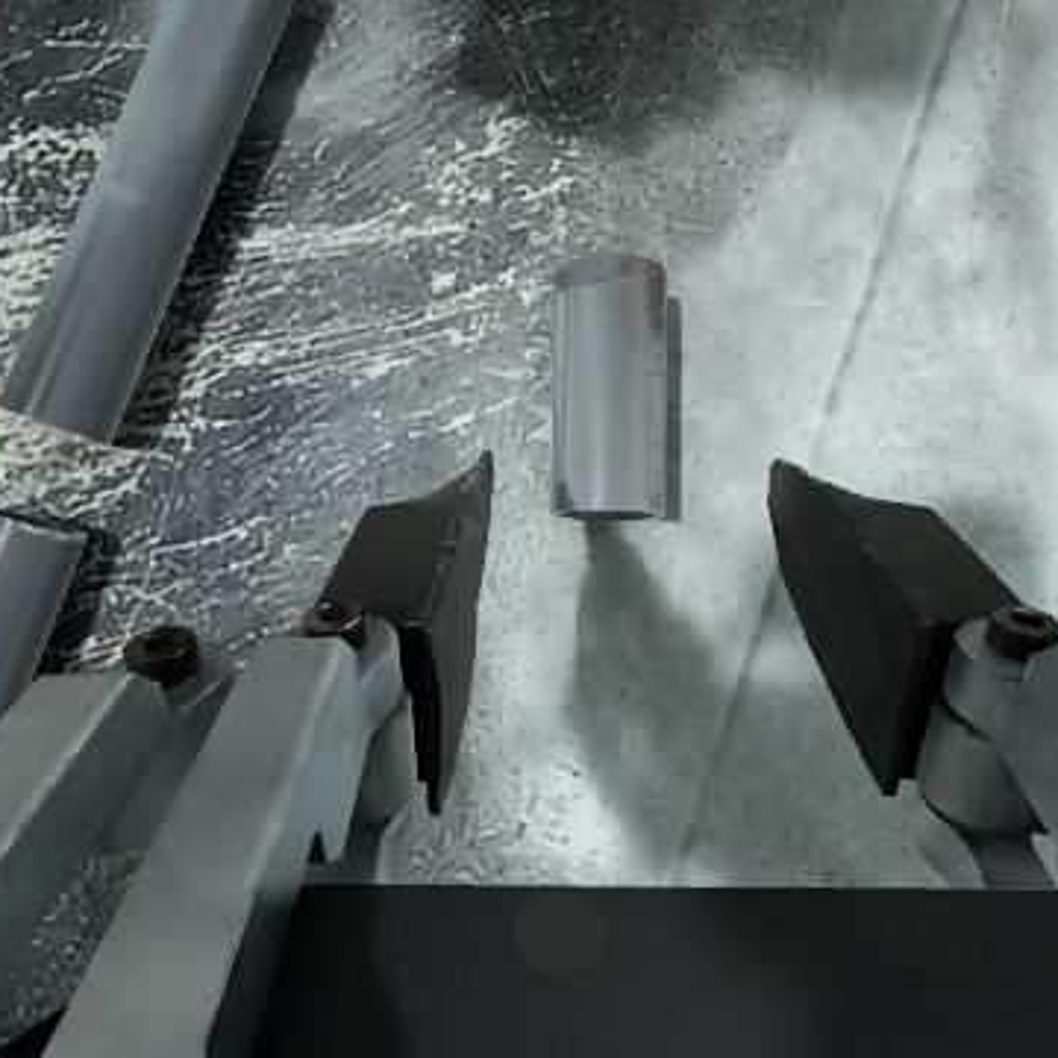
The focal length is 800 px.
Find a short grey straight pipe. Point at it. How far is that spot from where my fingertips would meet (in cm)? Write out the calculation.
Where the fingertips would meet: at (626, 472), depth ≈ 13.2 cm
Short grey straight pipe: at (601, 304), depth ≈ 16.3 cm
Forward = object depth − fingertip depth = 16.3 − 13.2 = 3.1 cm
Right of the fingertips ≈ -0.3 cm
Down from the fingertips ≈ -3.7 cm
Straight-line distance = √(forward² + right² + down²) = √(3.1² + (-0.3)² + (-3.7)²) = 4.8 cm
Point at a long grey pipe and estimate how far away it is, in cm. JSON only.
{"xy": [104, 362], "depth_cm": 16.7}
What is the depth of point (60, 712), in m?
0.048
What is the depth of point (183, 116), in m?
0.169
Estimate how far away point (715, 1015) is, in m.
0.038
